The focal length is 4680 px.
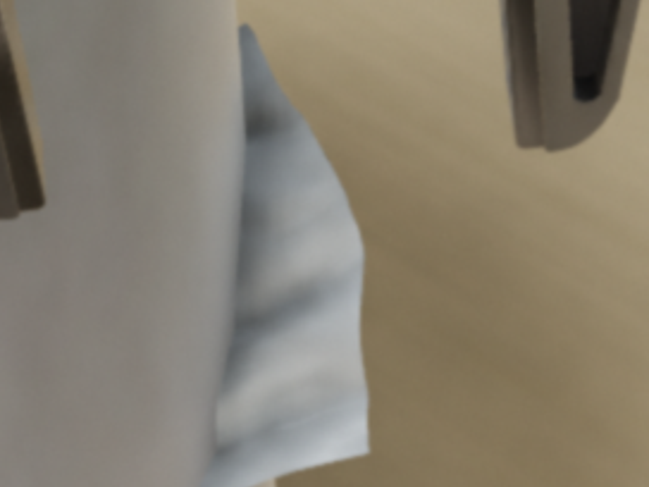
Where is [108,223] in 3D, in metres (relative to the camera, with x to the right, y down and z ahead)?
(-0.028, -0.003, 0.613)

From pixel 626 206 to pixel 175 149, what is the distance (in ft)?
0.866

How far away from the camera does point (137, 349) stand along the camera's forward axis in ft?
2.069

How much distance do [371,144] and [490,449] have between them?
0.315 feet

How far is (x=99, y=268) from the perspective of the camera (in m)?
0.615

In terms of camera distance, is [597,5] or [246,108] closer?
[597,5]

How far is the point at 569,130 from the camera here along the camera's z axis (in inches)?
17.82

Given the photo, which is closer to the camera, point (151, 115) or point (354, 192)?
point (151, 115)

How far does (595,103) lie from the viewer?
1.475ft

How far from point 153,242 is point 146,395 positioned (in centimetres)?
2.3

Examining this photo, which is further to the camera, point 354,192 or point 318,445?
point 354,192

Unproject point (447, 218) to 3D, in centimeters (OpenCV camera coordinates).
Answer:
(2.3, -0.5, 88.2)

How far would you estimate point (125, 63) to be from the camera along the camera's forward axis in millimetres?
604

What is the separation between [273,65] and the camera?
92.7 centimetres

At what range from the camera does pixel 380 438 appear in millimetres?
833

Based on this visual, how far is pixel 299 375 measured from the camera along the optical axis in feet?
2.178

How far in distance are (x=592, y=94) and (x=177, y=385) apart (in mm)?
204
